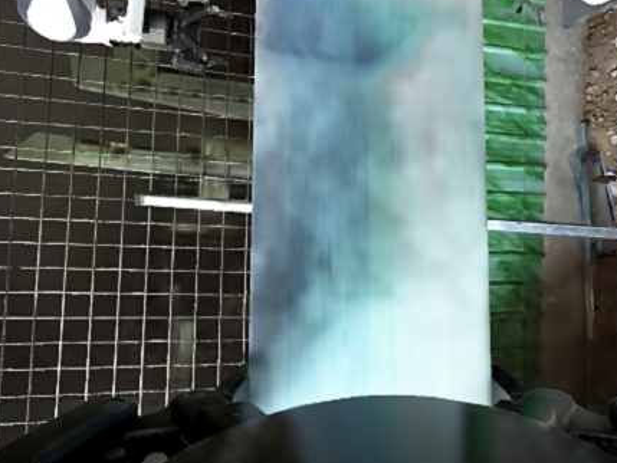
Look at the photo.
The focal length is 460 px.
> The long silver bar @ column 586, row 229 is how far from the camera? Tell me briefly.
Somewhere near 98 centimetres.
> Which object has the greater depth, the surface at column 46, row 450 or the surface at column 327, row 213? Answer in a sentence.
The surface at column 327, row 213, it's more distant.
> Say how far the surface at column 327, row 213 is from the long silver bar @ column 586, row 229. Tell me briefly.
~103 centimetres
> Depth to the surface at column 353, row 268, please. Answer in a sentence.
It's about 14 centimetres away.
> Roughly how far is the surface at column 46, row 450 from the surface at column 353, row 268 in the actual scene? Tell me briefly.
Roughly 9 centimetres in a straight line.
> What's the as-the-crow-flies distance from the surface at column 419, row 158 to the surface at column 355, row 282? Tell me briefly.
Close to 4 centimetres.
